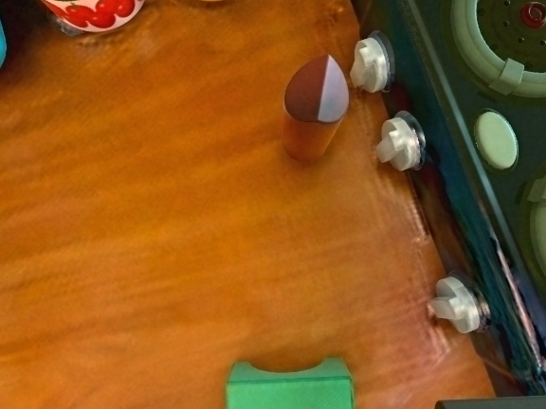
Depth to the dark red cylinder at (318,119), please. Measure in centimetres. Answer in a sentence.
The camera is 14.4 centimetres from the dark red cylinder at (318,119).

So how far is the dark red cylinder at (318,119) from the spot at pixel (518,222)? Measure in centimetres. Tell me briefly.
That's roughly 11.4 centimetres.

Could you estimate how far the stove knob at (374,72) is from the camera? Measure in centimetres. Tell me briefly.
Maybe 19.8 centimetres.

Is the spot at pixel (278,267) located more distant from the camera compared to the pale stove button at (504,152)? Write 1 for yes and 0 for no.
1

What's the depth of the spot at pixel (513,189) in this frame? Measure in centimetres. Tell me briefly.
It's roughly 17.8 centimetres from the lens.

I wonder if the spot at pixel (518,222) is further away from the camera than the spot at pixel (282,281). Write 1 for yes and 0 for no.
0

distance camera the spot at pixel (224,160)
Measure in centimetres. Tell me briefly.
The depth is 22.1 centimetres.

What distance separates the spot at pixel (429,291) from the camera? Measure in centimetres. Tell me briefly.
About 21.3 centimetres.

